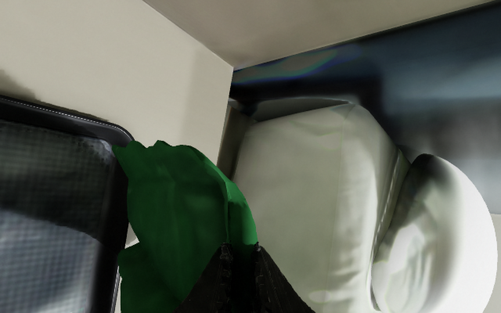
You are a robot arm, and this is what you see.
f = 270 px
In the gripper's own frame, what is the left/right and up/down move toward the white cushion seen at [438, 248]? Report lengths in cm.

Go 26.3 cm right and 18.9 cm down.

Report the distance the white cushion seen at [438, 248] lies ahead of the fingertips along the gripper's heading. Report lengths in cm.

Roughly 20.2 cm ahead of the tips.

